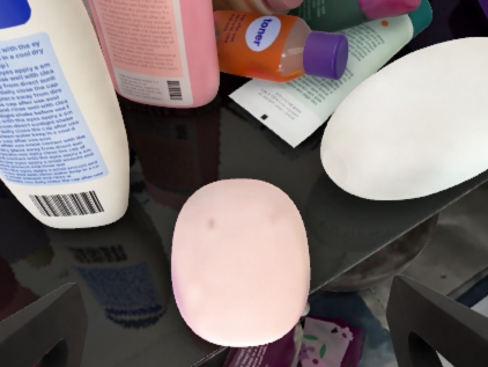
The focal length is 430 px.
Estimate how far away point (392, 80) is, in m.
0.209
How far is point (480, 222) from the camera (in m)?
0.547
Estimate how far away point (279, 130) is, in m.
0.256
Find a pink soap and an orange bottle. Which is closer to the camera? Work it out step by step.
Pink soap: pixel (241, 246), depth ≈ 19.4 cm
Orange bottle: pixel (245, 43), depth ≈ 25.8 cm
Compare the depths: 19.4 < 25.8
Closer to the camera: pink soap
